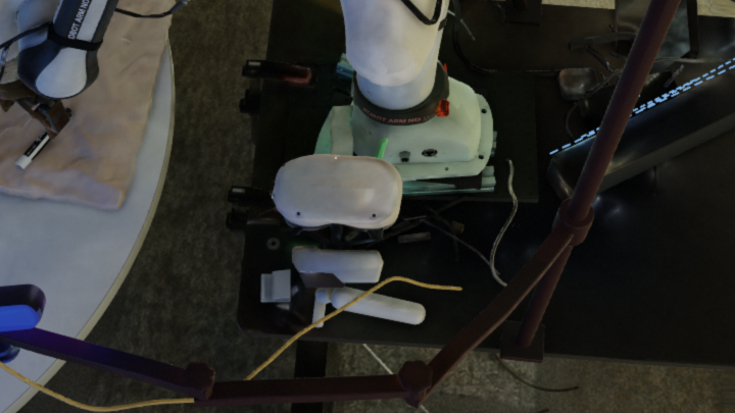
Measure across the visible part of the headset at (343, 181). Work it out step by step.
Actual size ~ 15.5 cm
Edges: (285, 221), (379, 158)
Size in pixels = sqrt((379 - 285)**2 + (221 - 158)**2) = 113 px
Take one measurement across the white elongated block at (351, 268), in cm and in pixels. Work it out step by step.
Actual size ~ 11.5 cm
Edges: (304, 284), (382, 259)
Size in pixels = sqrt((382 - 304)**2 + (284 - 259)**2) = 82 px
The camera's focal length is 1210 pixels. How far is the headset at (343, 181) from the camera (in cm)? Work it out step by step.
Depth = focal length * actual size / size in pixels = 1210 * 15.5 / 113 = 166.0 cm
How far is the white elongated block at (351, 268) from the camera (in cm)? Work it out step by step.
Depth = focal length * actual size / size in pixels = 1210 * 11.5 / 82 = 169.7 cm
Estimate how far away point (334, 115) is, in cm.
172.2
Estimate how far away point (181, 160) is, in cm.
267.5
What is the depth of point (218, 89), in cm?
276.4
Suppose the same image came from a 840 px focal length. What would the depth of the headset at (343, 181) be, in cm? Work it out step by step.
Depth = focal length * actual size / size in pixels = 840 * 15.5 / 113 = 115.2 cm
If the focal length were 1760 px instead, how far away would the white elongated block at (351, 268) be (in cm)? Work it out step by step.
Depth = focal length * actual size / size in pixels = 1760 * 11.5 / 82 = 246.8 cm
